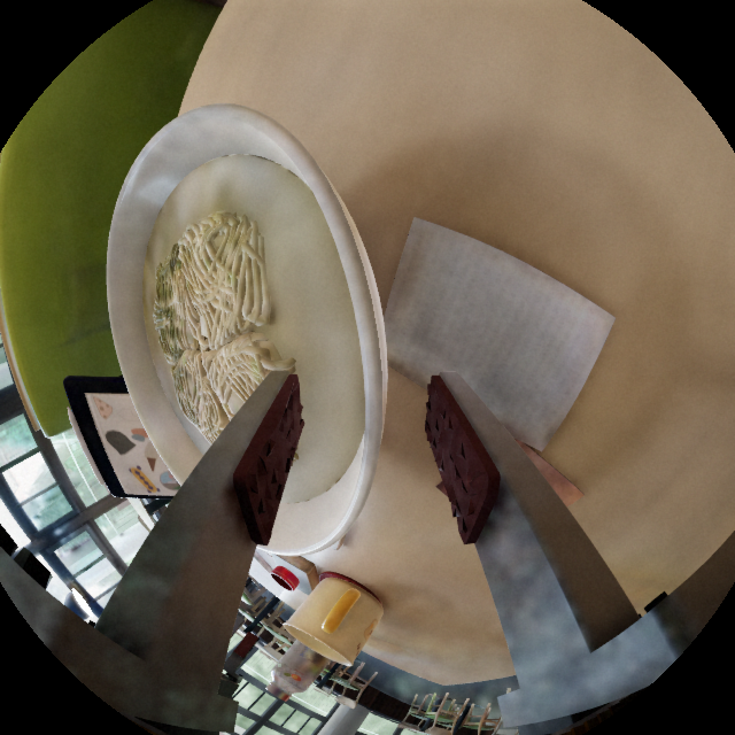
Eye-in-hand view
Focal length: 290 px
Can you confirm the jaws are lined up with the spot at (x=239, y=326) to within 2 centimeters?
=> no
how far is the cream mug away from the gripper tips
=> 30.8 centimeters
In the gripper's own coordinates, how far up or down is the spot at (x=167, y=420) from its approach axis?
=> down: 6.1 centimeters
Moving forward 9.2 centimeters along where it's aimed, does the hand stay short of the spot at (x=239, y=326)?
=> no
Report the distance the spot at (x=167, y=420) lies ahead of the fingertips along the gripper's heading.
=> 8.4 centimeters
What's the spacing between the jaw tips and the spot at (x=327, y=385)?
=> 2.4 centimeters
